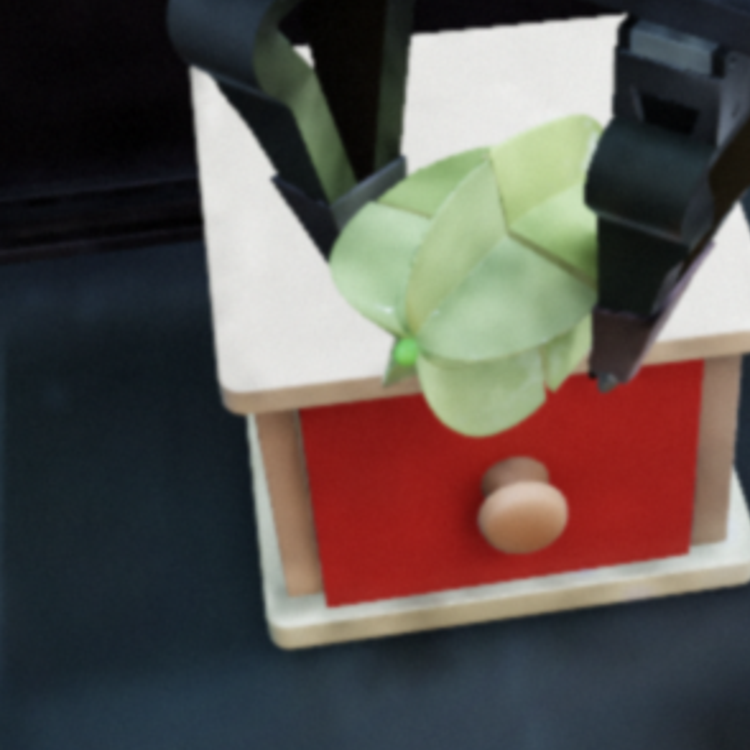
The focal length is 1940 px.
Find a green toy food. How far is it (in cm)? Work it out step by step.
Position in the image: (414, 284)
Endpoints: (378, 204), (541, 402)
Size in pixels = √((541 − 378)² + (402 − 204)²) = 256 px
Physical size ≈ 5.1 cm
Distance from the camera = focal length × physical size ÷ size in pixels = 1940 × 5.1 ÷ 256 = 38.6 cm
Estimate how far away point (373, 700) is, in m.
0.564
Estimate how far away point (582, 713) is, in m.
0.562
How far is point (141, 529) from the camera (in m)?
0.607
